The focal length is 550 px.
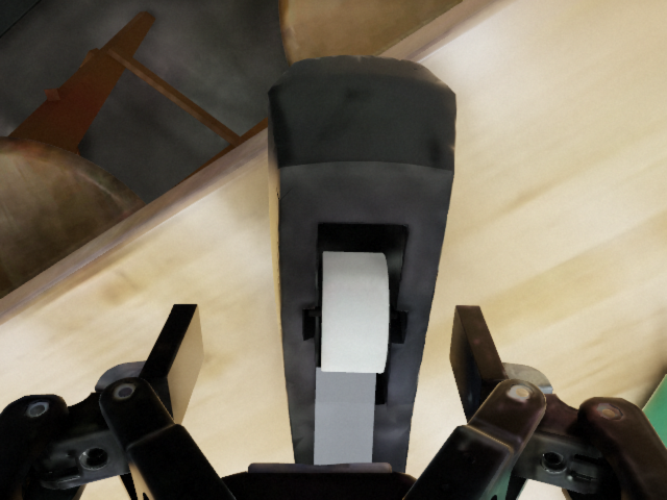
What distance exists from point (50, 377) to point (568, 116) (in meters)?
0.239

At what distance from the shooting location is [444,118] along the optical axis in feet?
0.499

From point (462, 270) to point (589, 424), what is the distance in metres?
0.103

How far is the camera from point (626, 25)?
0.583 feet

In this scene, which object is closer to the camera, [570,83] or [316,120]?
[316,120]

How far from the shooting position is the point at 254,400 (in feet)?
0.828

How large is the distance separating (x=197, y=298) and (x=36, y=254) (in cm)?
43.5

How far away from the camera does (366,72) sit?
6.42 inches

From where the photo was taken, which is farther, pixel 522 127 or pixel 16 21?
pixel 16 21

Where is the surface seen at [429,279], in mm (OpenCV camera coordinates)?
(28, 9, 161)

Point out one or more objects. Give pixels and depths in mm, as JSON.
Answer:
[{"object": "black tape dispenser", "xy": [345, 268], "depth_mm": 168}]

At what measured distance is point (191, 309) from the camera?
168mm

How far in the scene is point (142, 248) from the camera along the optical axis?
0.707ft

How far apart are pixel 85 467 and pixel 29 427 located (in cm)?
1.8

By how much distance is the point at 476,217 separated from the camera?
0.687 feet

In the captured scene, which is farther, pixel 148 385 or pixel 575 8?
pixel 575 8

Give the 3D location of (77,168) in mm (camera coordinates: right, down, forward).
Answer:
(-249, -80, 536)

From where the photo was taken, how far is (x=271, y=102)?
6.20 inches
